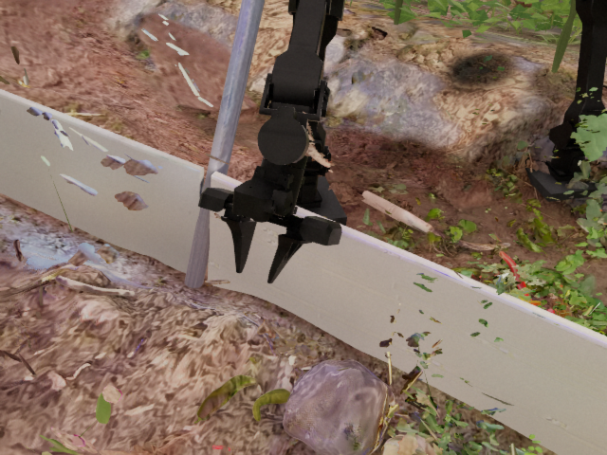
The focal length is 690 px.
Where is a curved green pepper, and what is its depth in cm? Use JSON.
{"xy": [223, 393], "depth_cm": 95.2}
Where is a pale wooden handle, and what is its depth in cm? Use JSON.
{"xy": [419, 225], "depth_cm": 132.4}
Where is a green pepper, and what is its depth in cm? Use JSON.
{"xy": [275, 395], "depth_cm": 94.9}
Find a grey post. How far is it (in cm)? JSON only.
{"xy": [234, 91], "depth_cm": 98.6}
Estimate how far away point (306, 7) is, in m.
0.951
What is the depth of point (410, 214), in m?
1.339
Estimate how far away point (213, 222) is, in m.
1.067
